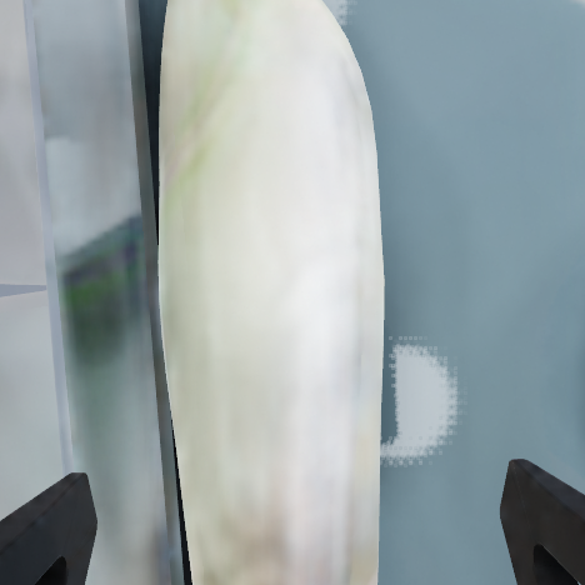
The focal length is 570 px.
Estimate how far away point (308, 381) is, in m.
0.136
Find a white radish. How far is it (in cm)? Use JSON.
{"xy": [234, 205], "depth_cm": 14.1}
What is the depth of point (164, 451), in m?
0.173
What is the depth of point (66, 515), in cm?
9.7
